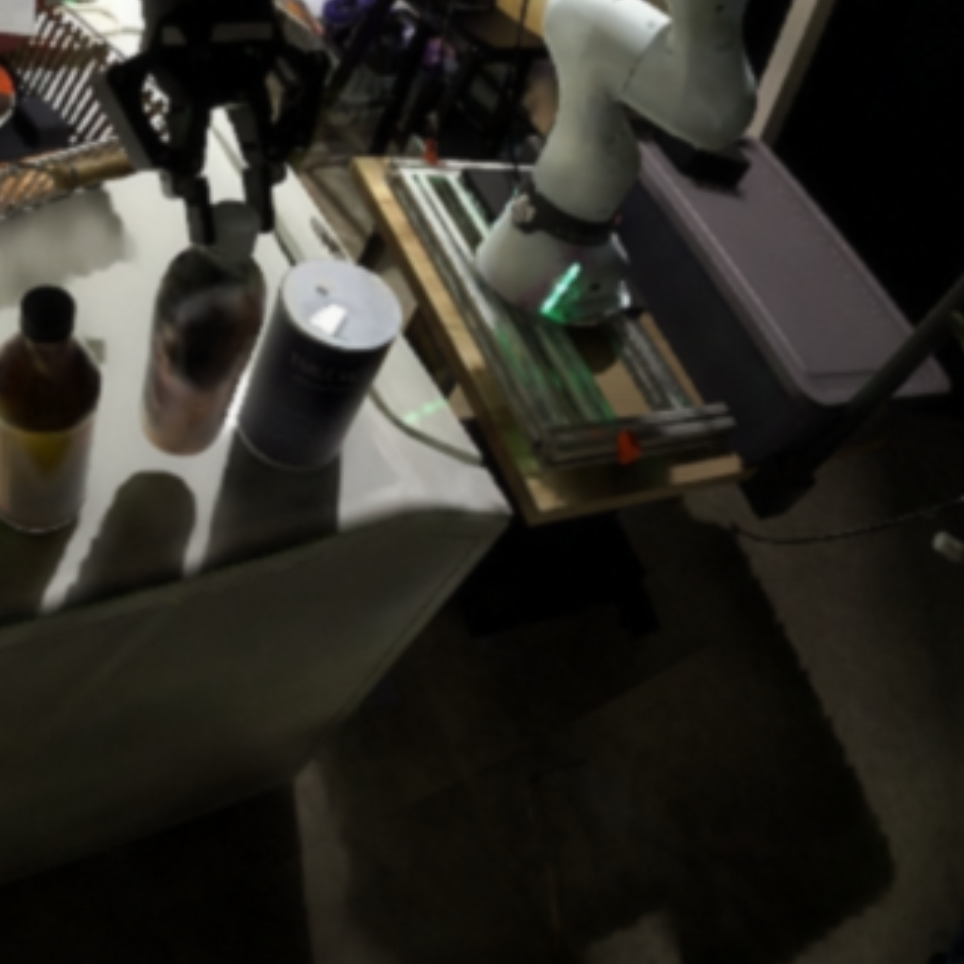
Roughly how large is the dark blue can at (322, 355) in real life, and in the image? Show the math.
Physical span: about 15.8 cm
Edge pixels: (284, 469), (354, 264)
Span in the image = sqrt((354 - 284)^2 + (469 - 264)^2) = 217 px
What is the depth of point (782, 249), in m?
1.25
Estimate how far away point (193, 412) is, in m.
0.56
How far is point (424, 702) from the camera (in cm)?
158.8
